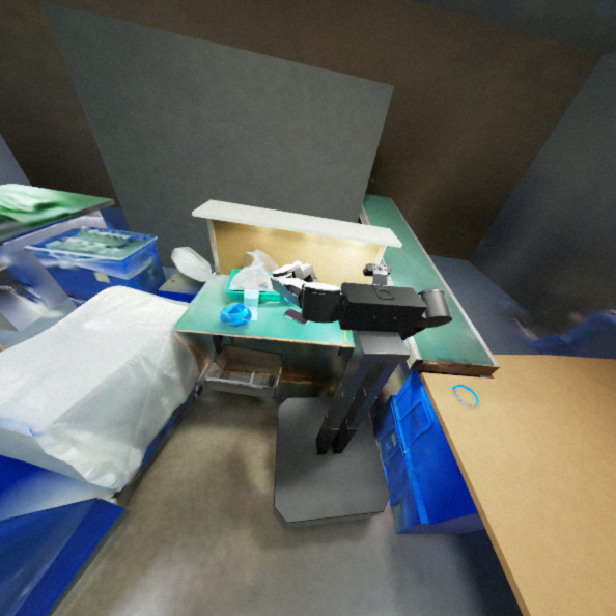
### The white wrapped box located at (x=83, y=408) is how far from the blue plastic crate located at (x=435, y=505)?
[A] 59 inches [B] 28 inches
A

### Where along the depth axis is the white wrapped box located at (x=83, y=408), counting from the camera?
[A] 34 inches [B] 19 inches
A

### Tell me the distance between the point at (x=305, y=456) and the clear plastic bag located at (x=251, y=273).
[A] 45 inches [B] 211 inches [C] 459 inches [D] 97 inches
A

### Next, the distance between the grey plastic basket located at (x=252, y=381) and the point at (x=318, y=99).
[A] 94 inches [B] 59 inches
A

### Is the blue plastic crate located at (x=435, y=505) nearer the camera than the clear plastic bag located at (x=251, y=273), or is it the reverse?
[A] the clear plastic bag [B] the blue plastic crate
B

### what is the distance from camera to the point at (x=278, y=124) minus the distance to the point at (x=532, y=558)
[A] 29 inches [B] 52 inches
B

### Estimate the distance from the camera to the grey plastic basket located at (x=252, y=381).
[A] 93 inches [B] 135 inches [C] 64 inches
C

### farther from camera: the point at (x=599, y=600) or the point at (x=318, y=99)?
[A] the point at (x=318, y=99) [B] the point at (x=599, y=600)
A

